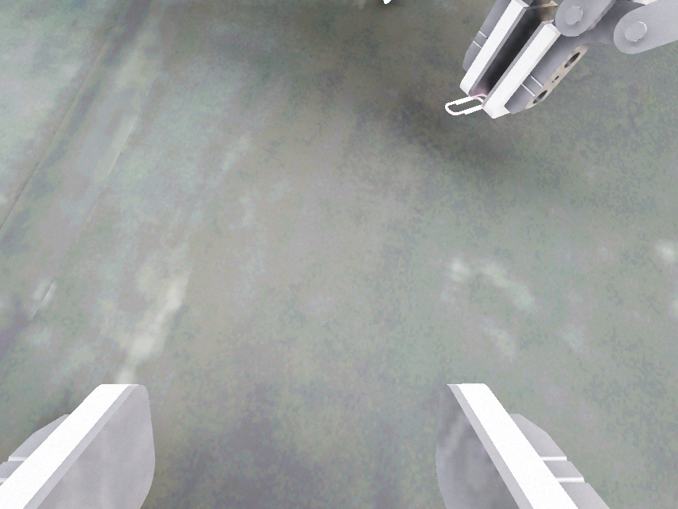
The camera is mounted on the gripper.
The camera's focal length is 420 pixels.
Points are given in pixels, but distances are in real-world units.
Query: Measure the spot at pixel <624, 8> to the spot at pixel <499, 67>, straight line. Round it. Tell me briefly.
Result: Just about 5 cm.
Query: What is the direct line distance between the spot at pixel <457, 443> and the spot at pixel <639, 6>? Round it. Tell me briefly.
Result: Just about 14 cm.
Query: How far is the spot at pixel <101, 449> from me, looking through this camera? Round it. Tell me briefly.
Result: 6 cm, roughly.
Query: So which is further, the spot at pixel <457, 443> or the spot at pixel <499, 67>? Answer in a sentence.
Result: The spot at pixel <499, 67> is further.
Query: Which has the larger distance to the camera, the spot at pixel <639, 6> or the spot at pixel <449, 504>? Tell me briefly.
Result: Probably the spot at pixel <639, 6>.
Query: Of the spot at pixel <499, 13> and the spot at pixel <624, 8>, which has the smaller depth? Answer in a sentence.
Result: It's the spot at pixel <624, 8>.
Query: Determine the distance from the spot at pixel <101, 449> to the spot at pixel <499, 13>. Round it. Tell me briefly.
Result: Looks like 18 cm.
